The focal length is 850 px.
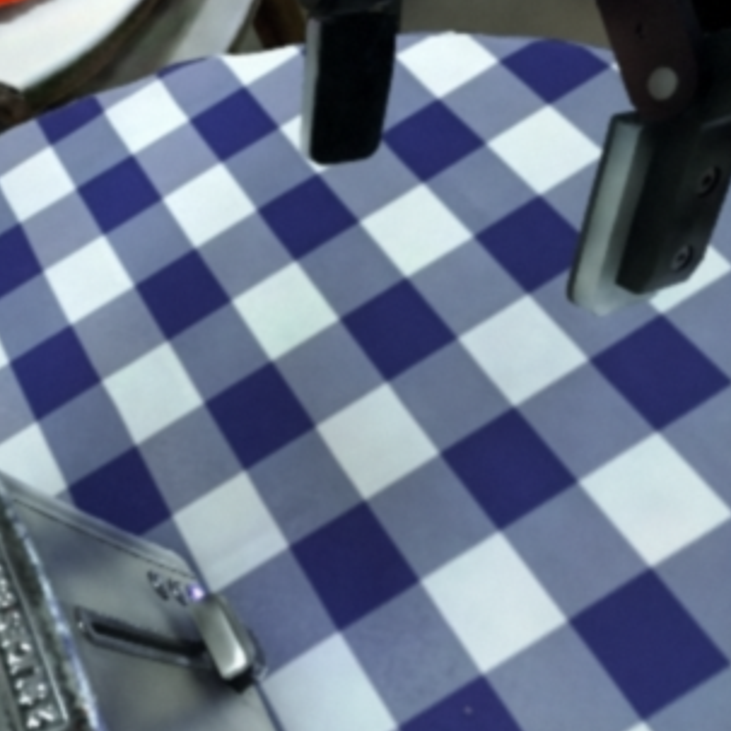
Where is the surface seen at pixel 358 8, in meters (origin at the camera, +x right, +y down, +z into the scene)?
(-0.003, -0.089, 0.213)

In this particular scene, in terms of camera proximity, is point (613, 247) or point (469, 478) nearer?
point (613, 247)

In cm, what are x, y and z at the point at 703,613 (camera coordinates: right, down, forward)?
(12.8, 9.7, 35.6)

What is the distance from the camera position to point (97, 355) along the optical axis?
0.437 m

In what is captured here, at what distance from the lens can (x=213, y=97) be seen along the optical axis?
51.0 cm

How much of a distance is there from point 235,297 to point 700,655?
0.262 meters

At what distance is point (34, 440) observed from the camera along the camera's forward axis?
16.46 inches

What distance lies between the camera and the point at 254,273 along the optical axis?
0.449m

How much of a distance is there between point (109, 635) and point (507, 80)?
1.241 feet

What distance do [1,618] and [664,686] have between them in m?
0.257

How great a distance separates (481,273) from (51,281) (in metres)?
0.236

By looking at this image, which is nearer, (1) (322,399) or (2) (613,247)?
(2) (613,247)

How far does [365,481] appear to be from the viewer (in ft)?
1.286

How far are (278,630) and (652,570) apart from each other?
0.155 meters

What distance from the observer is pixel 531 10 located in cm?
152.7

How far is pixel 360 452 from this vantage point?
39.9 centimetres

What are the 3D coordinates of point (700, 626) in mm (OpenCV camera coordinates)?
(126, 101, 354)

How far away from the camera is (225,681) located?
1.003 feet

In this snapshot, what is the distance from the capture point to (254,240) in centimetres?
45.9

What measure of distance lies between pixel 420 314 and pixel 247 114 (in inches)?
6.87
